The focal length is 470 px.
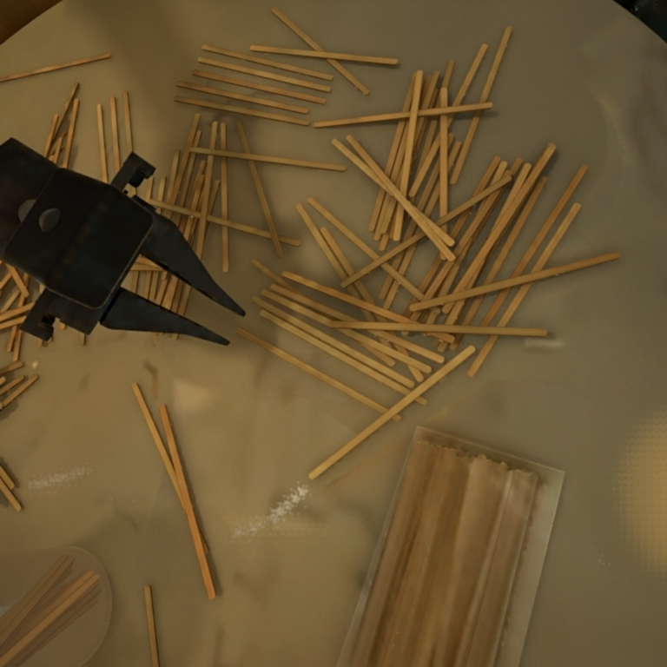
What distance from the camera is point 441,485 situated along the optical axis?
10.89 inches

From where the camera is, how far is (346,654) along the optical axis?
27.5cm

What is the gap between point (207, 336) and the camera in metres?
0.283

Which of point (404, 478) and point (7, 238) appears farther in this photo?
point (404, 478)

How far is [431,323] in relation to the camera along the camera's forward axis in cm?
30.8

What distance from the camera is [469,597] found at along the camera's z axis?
260 millimetres

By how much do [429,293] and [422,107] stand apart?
0.473 ft

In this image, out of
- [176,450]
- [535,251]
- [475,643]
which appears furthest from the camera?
[176,450]

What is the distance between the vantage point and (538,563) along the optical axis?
26.4cm

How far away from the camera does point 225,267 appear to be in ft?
1.175

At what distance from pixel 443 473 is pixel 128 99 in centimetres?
41.0

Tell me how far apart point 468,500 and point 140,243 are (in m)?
0.218

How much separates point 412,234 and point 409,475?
160 mm

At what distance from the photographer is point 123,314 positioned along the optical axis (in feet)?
0.790

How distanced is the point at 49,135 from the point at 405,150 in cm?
31.8

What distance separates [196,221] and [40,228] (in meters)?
0.208

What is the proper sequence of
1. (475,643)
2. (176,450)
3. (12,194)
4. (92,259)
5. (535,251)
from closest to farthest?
(92,259) < (12,194) < (475,643) < (535,251) < (176,450)

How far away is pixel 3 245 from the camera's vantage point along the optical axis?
0.730 ft

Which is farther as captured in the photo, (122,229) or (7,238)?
(7,238)

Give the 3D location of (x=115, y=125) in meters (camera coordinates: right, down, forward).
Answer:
(-0.194, -0.184, 0.421)

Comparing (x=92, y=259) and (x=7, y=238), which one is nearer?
(x=92, y=259)

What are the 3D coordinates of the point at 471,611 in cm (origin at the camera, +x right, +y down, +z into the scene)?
(7.5, 15.1, 25.8)

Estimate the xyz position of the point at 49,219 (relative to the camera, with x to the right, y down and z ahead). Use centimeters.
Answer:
(-10.0, -4.0, 16.7)
